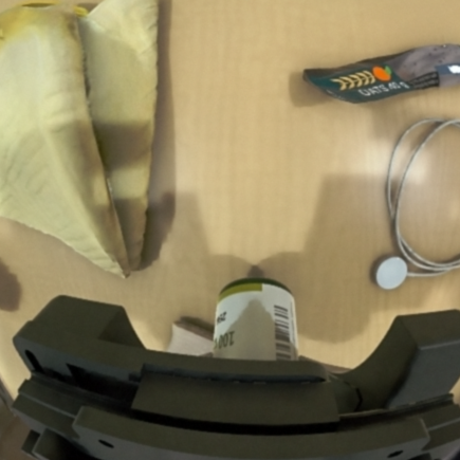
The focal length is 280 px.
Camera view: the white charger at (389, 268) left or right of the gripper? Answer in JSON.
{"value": "right"}
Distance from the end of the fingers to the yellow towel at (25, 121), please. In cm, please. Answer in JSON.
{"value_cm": 20.8}
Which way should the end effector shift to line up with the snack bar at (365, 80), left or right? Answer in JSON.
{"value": "right"}
